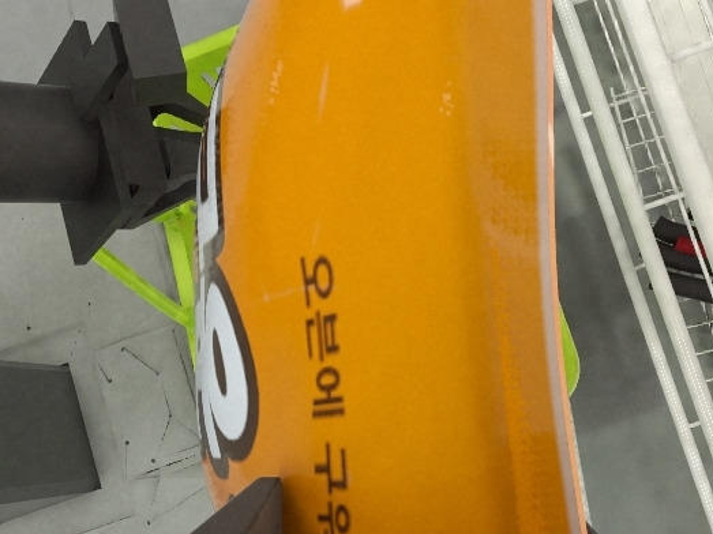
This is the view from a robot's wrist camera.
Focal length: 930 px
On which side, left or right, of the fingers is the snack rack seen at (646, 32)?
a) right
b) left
a
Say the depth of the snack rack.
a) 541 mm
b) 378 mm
b
